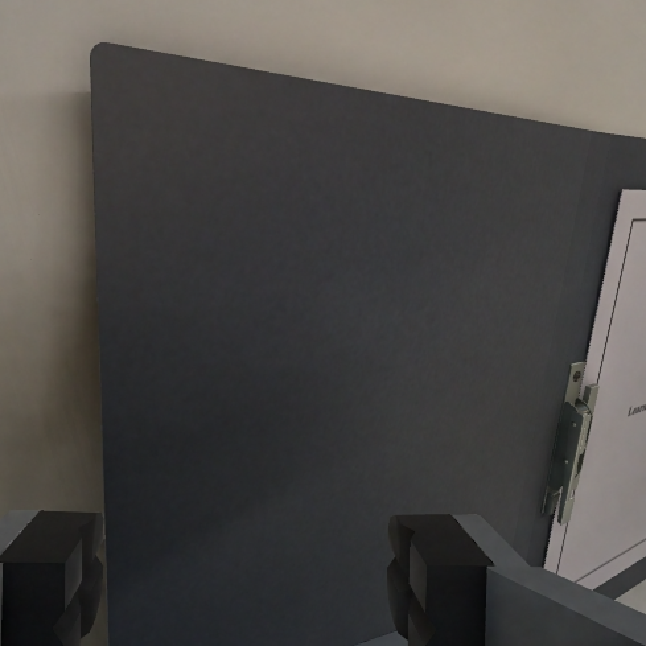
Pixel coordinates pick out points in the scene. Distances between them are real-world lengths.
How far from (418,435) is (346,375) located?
61mm

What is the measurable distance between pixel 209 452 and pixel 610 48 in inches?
10.62

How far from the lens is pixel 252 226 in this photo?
0.135 m

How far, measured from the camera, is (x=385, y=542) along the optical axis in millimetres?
230

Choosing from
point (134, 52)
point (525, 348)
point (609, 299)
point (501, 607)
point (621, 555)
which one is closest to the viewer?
point (501, 607)

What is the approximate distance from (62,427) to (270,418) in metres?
0.067

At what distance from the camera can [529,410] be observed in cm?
29.3

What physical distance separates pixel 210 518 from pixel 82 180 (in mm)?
113

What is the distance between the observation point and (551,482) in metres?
0.331

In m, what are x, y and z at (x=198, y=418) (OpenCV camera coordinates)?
(-0.038, 0.028, 0.142)

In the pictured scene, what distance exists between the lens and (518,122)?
0.685ft

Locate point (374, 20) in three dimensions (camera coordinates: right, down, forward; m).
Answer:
(0.018, -0.110, 0.167)

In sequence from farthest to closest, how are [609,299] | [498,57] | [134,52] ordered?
[609,299], [498,57], [134,52]

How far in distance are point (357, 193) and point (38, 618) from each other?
0.135 m

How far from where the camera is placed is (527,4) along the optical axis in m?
0.207

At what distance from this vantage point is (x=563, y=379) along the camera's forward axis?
0.309m

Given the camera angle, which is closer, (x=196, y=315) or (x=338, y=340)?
(x=196, y=315)

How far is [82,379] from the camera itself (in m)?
0.146

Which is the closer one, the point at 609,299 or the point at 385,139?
the point at 385,139

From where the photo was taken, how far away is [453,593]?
72 mm

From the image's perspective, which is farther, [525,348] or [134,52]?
[525,348]

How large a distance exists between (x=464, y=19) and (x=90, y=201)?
16.3cm

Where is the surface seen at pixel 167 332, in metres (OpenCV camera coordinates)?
(-0.043, 0.002, 0.126)
